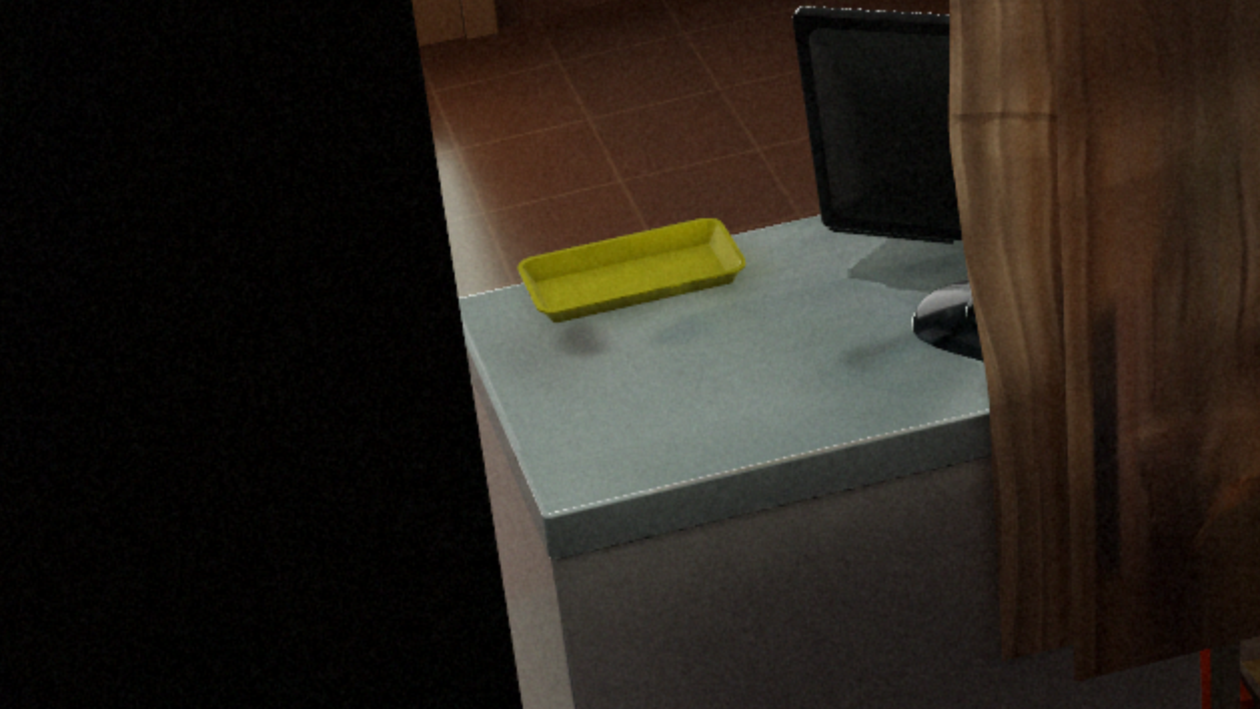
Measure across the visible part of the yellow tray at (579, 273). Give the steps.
Real size ≈ 24.9 cm
Edge pixels: (528, 293), (736, 246)
Size in the image = sqrt((736 - 528)^2 + (293 - 246)^2) = 213 px
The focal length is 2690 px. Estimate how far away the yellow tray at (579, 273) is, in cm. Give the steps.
Distance from the camera = focal length * real size / size in the image = 2690 * 24.9 / 213 = 314.5 cm
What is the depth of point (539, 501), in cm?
278.4
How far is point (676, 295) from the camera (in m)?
3.10
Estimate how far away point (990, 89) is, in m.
2.66
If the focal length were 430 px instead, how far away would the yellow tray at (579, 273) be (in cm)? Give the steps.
Distance from the camera = focal length * real size / size in the image = 430 * 24.9 / 213 = 50.3 cm
